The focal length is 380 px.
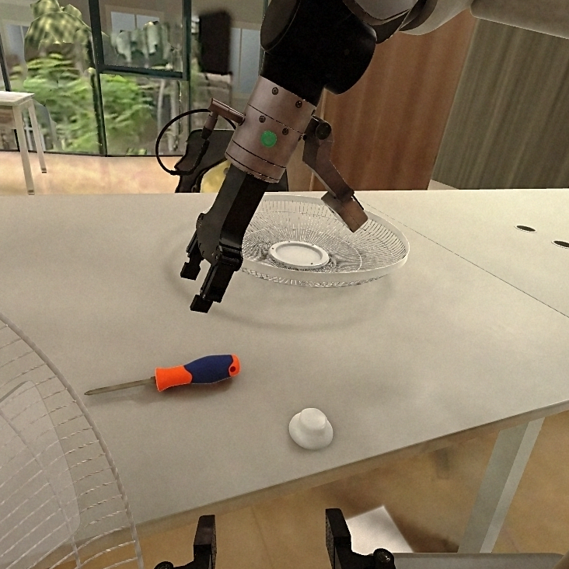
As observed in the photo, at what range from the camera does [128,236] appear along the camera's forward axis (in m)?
0.86

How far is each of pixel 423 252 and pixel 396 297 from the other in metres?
0.28

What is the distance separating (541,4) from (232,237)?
42.9cm

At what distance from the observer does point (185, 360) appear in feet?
1.71

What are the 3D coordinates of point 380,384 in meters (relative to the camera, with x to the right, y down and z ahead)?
(0.130, 0.135, 0.529)

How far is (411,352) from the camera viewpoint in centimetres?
60.0

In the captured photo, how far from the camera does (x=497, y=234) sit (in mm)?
1158

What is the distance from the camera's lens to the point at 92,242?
0.81 m

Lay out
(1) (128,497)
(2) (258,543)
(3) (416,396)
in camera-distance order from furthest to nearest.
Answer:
(2) (258,543) > (3) (416,396) > (1) (128,497)

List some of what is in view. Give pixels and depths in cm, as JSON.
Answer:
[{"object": "white blade cap", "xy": [317, 430], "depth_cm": 42.3}, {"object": "white fan stand", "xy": [17, 331], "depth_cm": 20.5}]

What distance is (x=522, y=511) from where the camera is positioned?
1230 mm

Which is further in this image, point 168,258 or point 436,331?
point 168,258

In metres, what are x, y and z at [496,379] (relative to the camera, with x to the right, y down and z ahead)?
(0.304, 0.136, 0.568)

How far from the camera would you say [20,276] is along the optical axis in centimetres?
65.7

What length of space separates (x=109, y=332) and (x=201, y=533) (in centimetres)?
45.0

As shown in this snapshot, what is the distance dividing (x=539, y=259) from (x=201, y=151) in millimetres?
997

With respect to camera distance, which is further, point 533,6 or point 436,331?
point 436,331

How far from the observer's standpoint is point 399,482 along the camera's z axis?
4.132ft
